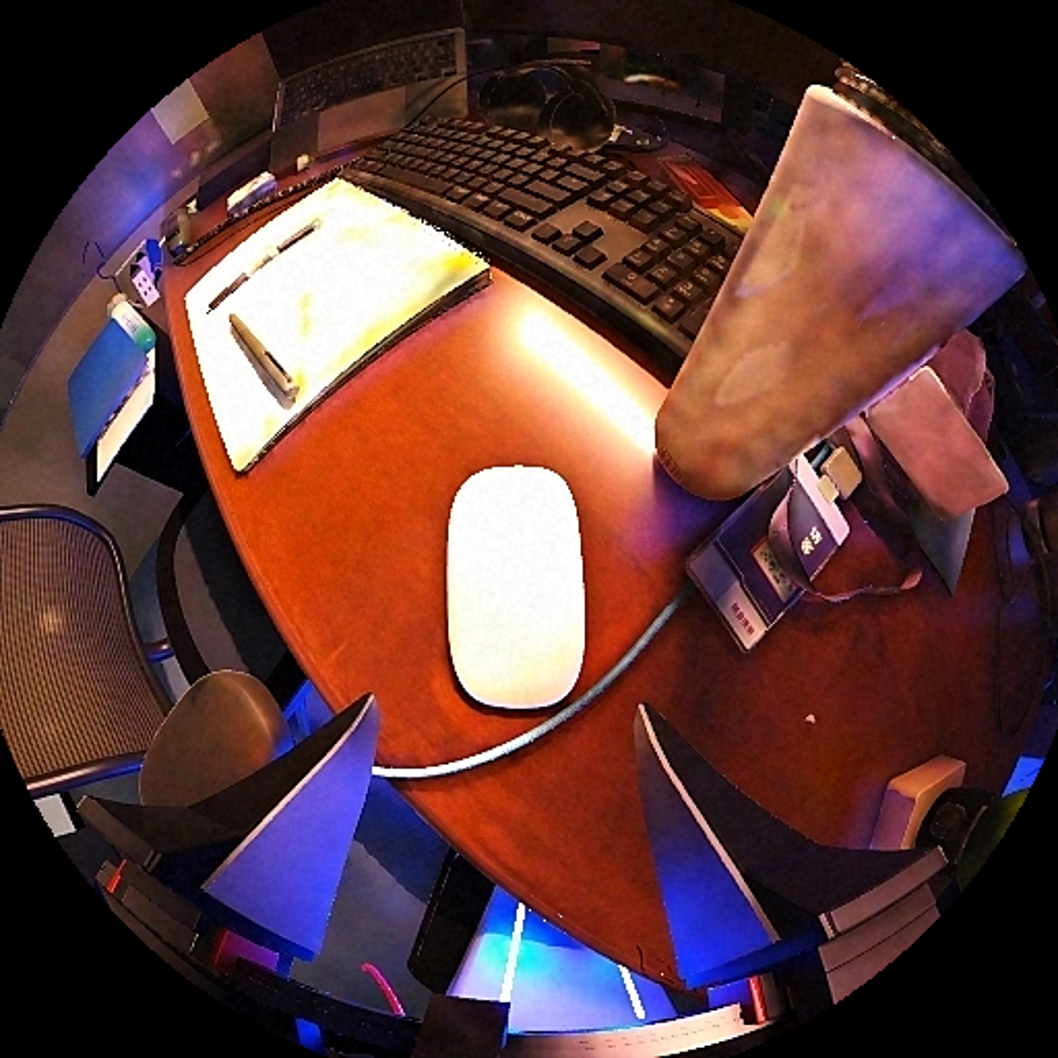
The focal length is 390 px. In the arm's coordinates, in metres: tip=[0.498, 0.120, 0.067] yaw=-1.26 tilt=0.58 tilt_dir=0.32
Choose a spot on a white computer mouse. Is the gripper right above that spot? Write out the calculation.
White computer mouse: pixel (501, 664)
Spot straight below the gripper: (520, 682)
Error right in the image ≈ -0.009 m
Error up in the image ≈ 0.008 m
Image right, in the arm's axes = (cos(yaw), sin(yaw)) = (cos(-1.26), sin(-1.26)) = (0.306, -0.952)
Image up, in the arm's axes = (-sin(yaw), cos(yaw)) = (0.952, 0.306)
Move = error right × image right + error up × image up = -0.009 × (0.306, -0.952) + 0.008 × (0.952, 0.306) = (0.005, 0.011) m
New position = tip + move = (0.498, 0.120) + (0.005, 0.011) = (0.503, 0.131) m
Distance to move = √(0.005² + 0.011²) = 0.012 m
Lined up (within 0.02 m)? 0.012 < 0.02, so yes
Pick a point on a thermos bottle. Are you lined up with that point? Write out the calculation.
Thermos bottle: pixel (773, 344)
Spot straight below the gripper: (520, 682)
Error right in the image ≈ 0.073 m
Error up in the image ≈ 0.096 m
Image right, in the arm's axes = (cos(yaw), sin(yaw)) = (cos(-1.26), sin(-1.26)) = (0.306, -0.952)
Image up, in the arm's axes = (-sin(yaw), cos(yaw)) = (0.952, 0.306)
Move = error right × image right + error up × image up = 0.073 × (0.306, -0.952) + 0.096 × (0.952, 0.306) = (0.114, -0.040) m
New position = tip + move = (0.498, 0.120) + (0.114, -0.040) = (0.612, 0.080) m
Distance to move = √(0.114² + (-0.040)²) = 0.121 m
Lined up (within 0.02 m)? 0.121 ≥ 0.02, so no
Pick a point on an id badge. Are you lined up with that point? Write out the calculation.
Id badge: pixel (749, 614)
Spot straight below the gripper: (520, 682)
Error right in the image ≈ 0.111 m
Error up in the image ≈ 0.026 m
Image right, in the arm's axes = (cos(yaw), sin(yaw)) = (cos(-1.26), sin(-1.26)) = (0.306, -0.952)
Image up, in the arm's axes = (-sin(yaw), cos(yaw)) = (0.952, 0.306)
Move = error right × image right + error up × image up = 0.111 × (0.306, -0.952) + 0.026 × (0.952, 0.306) = (0.059, -0.098) m
New position = tip + move = (0.498, 0.120) + (0.059, -0.098) = (0.557, 0.022) m
Distance to move = √(0.059² + (-0.098)²) = 0.114 m
Lined up (within 0.02 m)? 0.114 ≥ 0.02, so no
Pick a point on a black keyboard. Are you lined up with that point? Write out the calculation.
Black keyboard: pixel (637, 226)
Spot straight below the gripper: (520, 682)
Error right in the image ≈ 0.076 m
Error up in the image ≈ 0.272 m
Image right, in the arm's axes = (cos(yaw), sin(yaw)) = (cos(-1.26), sin(-1.26)) = (0.306, -0.952)
Image up, in the arm's axes = (-sin(yaw), cos(yaw)) = (0.952, 0.306)
Move = error right × image right + error up × image up = 0.076 × (0.306, -0.952) + 0.272 × (0.952, 0.306) = (0.282, 0.011) m
New position = tip + move = (0.498, 0.120) + (0.282, 0.011) = (0.780, 0.131) m
Distance to move = √(0.282² + 0.011²) = 0.282 m
Lined up (within 0.02 m)? 0.282 ≥ 0.02, so no
